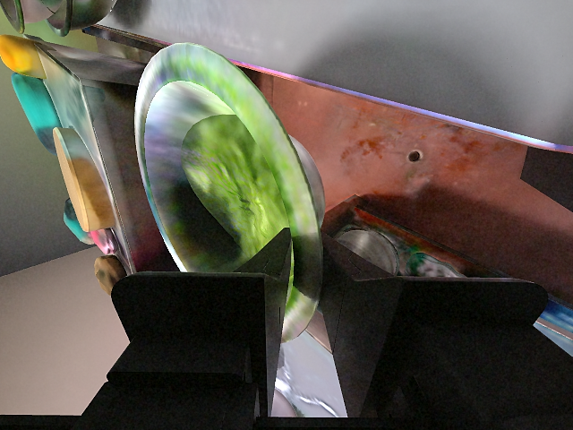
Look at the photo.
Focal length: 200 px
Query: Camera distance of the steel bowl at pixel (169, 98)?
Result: About 124 millimetres.
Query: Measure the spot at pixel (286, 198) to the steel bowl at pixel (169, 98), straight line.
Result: About 110 millimetres.
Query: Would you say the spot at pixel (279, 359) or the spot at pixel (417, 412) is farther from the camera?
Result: The spot at pixel (279, 359).
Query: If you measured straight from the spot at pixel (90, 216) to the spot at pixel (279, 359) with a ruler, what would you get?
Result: About 952 millimetres.
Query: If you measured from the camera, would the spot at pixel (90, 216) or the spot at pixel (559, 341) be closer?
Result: The spot at pixel (559, 341).
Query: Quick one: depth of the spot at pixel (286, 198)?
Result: About 78 millimetres.
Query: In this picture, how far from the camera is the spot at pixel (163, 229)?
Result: About 192 millimetres.
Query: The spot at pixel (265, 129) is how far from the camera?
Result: About 74 millimetres.
